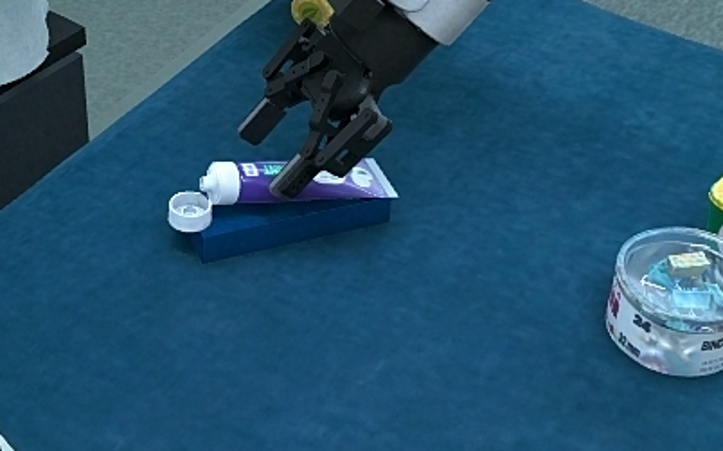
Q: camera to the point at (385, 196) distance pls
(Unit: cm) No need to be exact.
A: 109 centimetres
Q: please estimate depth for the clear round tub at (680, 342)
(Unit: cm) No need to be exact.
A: 98 centimetres
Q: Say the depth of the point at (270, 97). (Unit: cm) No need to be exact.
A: 106 centimetres
